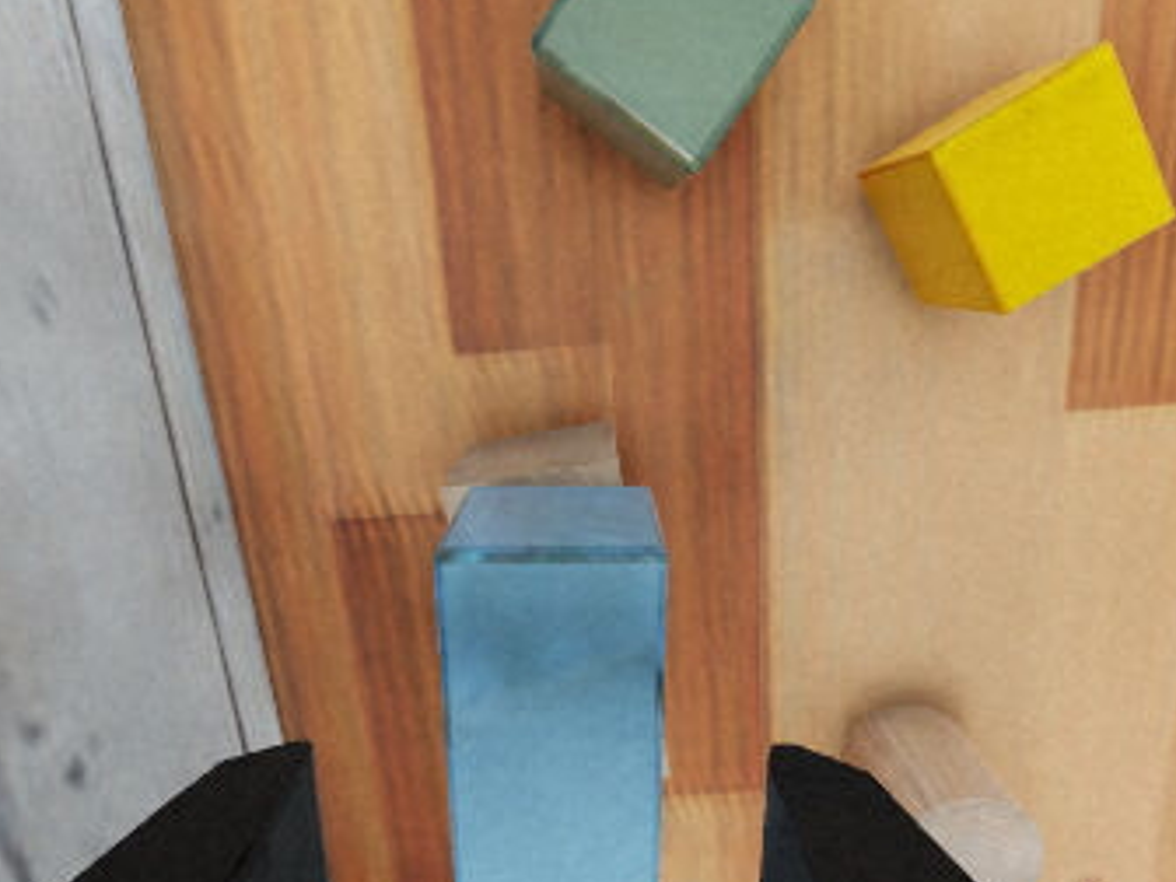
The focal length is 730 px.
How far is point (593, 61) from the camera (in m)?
0.102
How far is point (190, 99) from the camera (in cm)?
13.0
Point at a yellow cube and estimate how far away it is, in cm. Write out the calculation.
Location: (988, 222)
Edge pixels: (978, 98), (1069, 279)
Size in the image = √((1069 - 978)² + (279 - 98)²) = 203 px
Physical size ≈ 3.2 cm
Distance from the camera = focal length × physical size / size in the image = 730 × 3.2 / 203 = 11.5 cm
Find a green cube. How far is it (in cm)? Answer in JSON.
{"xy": [677, 8], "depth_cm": 10.1}
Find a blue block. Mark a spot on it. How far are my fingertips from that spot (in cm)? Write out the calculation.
Where the fingertips would meet: at (545, 817), depth ≈ 9.0 cm
Blue block: at (582, 635), depth ≈ 9.3 cm
Forward = object depth - fingertip depth = 9.3 - 9.0 = 0.3 cm
Right of the fingertips ≈ 0.5 cm
Down from the fingertips ≈ -2.2 cm
Straight-line distance = √(forward² + right² + down²) = √(0.3² + 0.5² + (-2.2)²) = 2.3 cm
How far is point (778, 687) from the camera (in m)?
0.161
